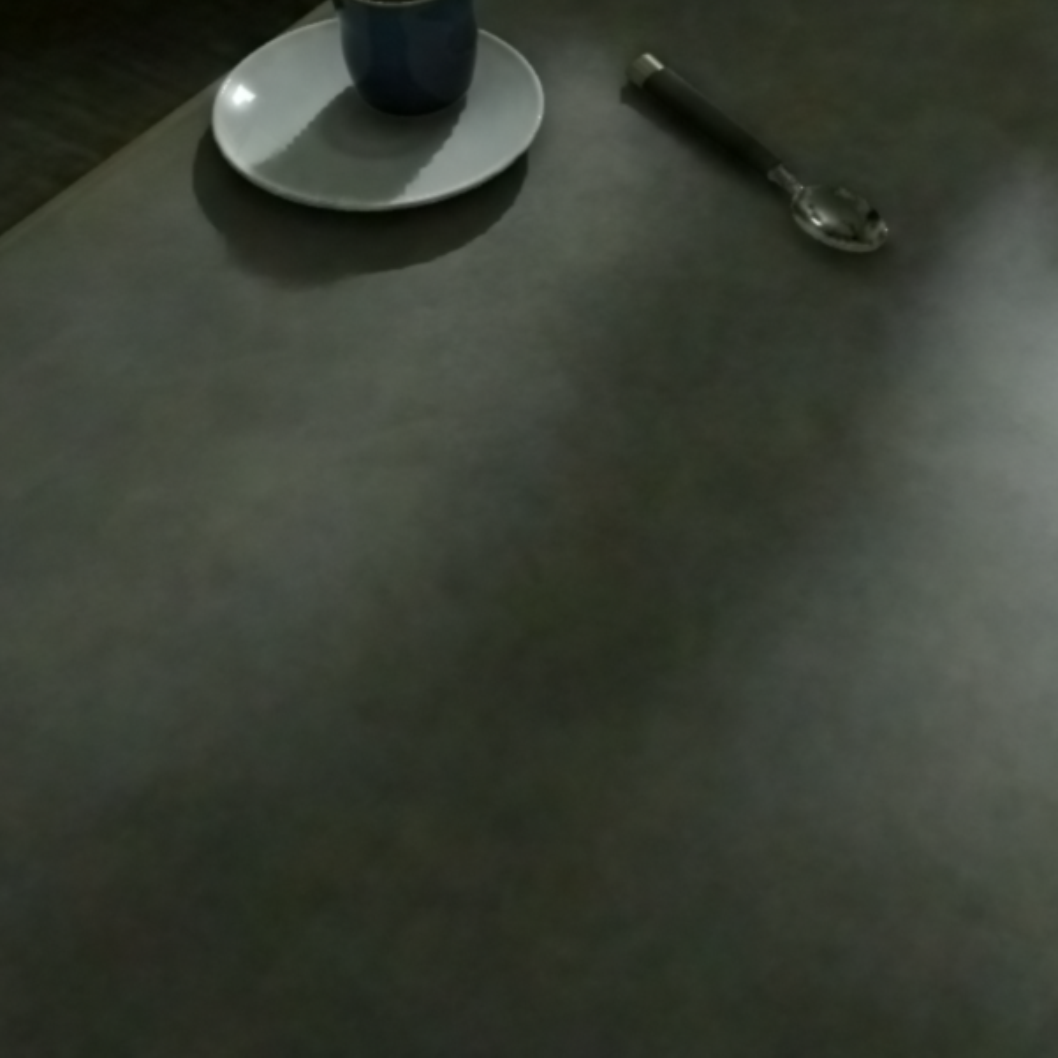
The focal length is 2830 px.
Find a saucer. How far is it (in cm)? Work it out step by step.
Location: (287, 125)
Edges: (213, 104), (538, 129)
Apparent size = √((538 − 213)² + (129 − 104)²) = 326 px
Actual size ≈ 14.0 cm
Distance from the camera = focal length × actual size / apparent size = 2830 × 14.0 / 326 = 121.5 cm
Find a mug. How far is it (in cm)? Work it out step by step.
Location: (398, 44)
Edges: (338, 21), (475, 10)
Apparent size = √((475 − 338)² + (21 − 10)²) = 137 px
Actual size ≈ 5.8 cm
Distance from the camera = focal length × actual size / apparent size = 2830 × 5.8 / 137 = 119.8 cm
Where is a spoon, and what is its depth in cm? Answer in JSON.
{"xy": [819, 219], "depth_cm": 120.1}
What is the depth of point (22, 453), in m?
1.068
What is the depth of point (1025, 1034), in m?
0.902
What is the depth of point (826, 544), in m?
1.060
